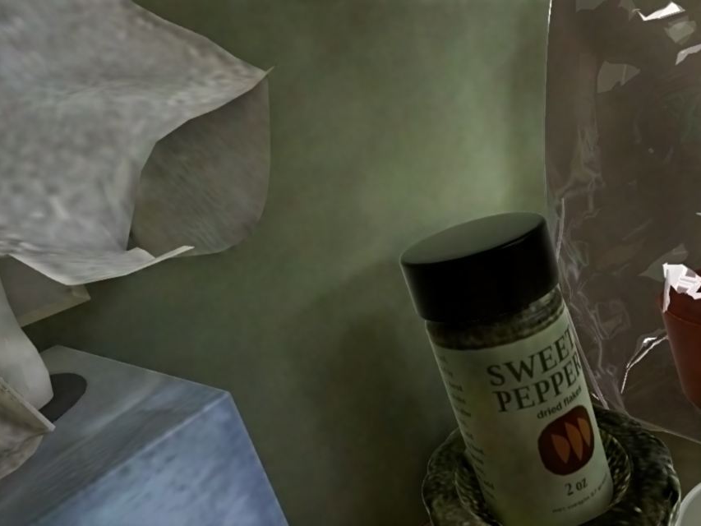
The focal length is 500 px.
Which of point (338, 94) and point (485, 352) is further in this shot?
point (338, 94)

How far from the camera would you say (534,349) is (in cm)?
15.4

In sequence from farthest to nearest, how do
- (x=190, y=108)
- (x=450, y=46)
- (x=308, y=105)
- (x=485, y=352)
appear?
1. (x=450, y=46)
2. (x=308, y=105)
3. (x=485, y=352)
4. (x=190, y=108)

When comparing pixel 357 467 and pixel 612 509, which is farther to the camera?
pixel 357 467

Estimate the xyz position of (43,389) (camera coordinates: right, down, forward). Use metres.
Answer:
(-0.064, 0.026, 0.104)

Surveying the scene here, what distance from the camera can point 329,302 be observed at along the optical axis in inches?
7.99

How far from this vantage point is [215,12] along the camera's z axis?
176mm

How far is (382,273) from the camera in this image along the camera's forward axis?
0.211 metres

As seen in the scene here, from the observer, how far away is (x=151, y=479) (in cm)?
7.1

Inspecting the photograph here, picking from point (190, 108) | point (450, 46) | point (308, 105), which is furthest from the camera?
point (450, 46)

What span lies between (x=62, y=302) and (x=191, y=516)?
11.3 centimetres

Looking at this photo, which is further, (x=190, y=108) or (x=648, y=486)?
(x=648, y=486)

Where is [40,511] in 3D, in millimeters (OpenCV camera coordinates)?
(-39, 31, 63)

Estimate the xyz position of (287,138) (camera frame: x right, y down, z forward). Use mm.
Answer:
(-24, -47, 190)

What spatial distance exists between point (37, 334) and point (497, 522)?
0.172 m

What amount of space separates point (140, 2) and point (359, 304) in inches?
5.24

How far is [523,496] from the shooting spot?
0.169 metres

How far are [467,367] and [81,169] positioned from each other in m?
0.130

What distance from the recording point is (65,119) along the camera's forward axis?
62 millimetres

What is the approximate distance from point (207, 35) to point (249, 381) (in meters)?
0.126

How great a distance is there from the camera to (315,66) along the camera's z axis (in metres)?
0.192

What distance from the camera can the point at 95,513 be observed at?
66 millimetres

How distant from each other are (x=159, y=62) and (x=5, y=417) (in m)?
0.058
